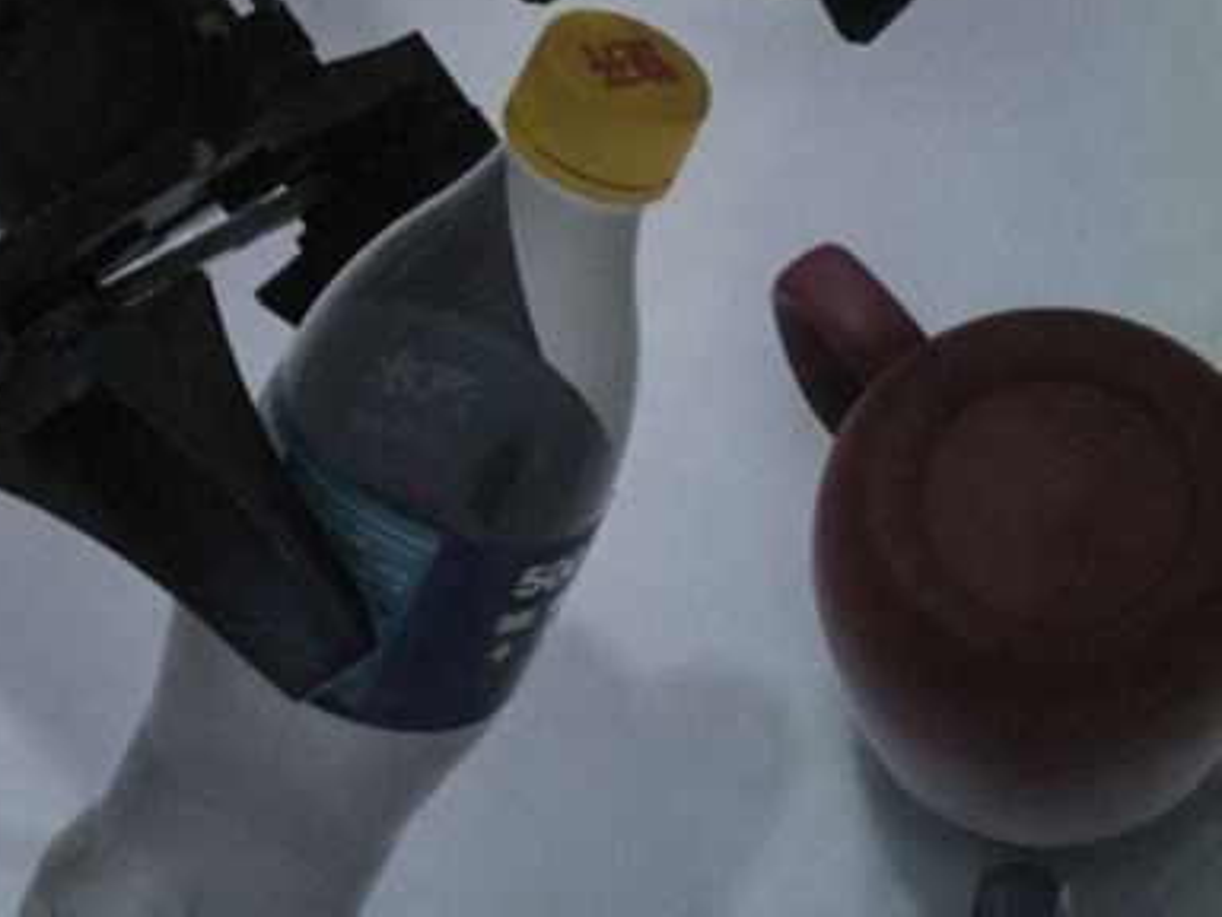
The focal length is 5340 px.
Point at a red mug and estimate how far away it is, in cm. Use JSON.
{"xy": [1077, 721], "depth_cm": 99.8}
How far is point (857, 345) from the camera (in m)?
1.044
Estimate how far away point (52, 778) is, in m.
1.108
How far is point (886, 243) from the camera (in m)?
1.134
